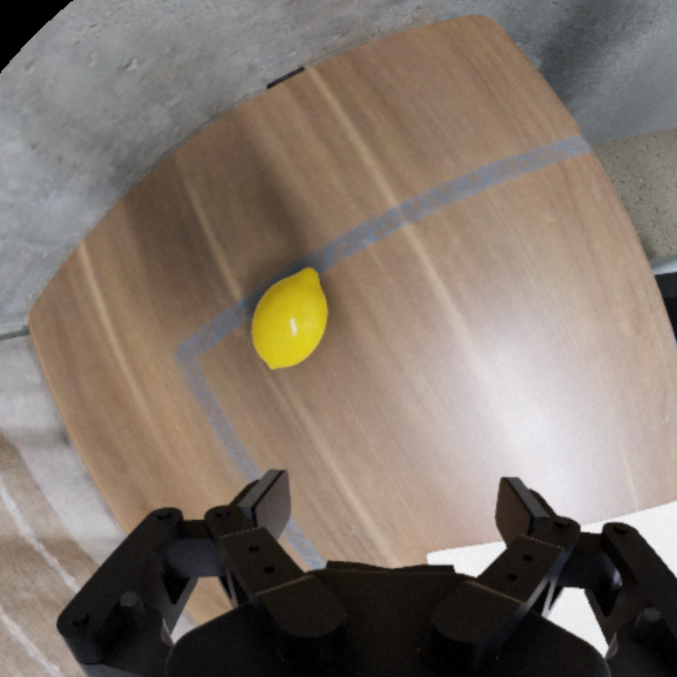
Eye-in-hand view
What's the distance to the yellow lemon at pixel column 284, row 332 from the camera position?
28.9 centimetres.
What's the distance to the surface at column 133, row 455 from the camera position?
39.5 centimetres.
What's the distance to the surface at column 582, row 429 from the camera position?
30.2 centimetres.
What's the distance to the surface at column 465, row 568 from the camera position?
32.5 centimetres.
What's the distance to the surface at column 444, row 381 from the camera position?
32.7 centimetres.
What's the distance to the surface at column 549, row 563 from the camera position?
5.8 centimetres.
